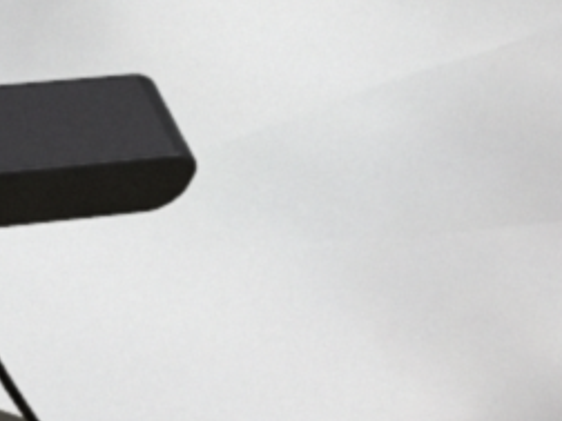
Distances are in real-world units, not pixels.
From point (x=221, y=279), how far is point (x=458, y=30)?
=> Estimated: 0.16 meters.
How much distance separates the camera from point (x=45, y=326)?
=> Roughly 1.52 meters.
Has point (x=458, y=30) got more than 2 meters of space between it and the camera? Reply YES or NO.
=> NO
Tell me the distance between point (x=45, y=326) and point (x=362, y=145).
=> 0.16 meters
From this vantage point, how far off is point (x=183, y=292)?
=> About 1.53 meters.
